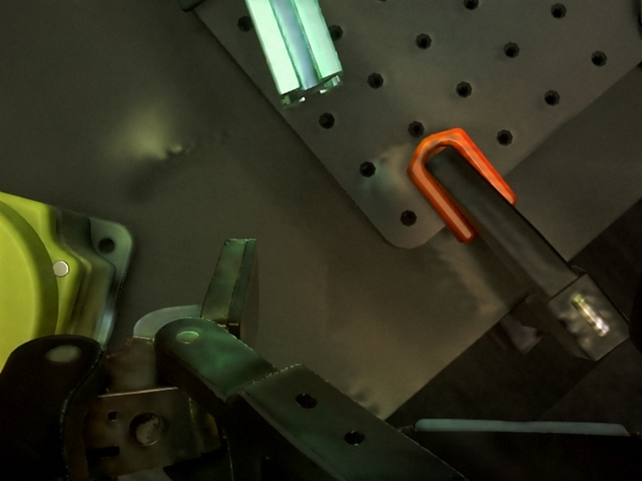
the surface at (225,255) distance from viewpoint: 14.6 centimeters
foreground pick, the surface at (528,180) vs the surface at (89,442): the surface at (89,442)
depth at the surface at (392,108): 28.9 centimeters
camera-to-surface at (110,383) distance: 11.1 centimeters
measured depth of the surface at (262,2): 26.4 centimeters
the surface at (306,215) → the surface at (89,442) length: 19.4 centimeters
the surface at (306,215) depth (from camera): 29.9 centimeters
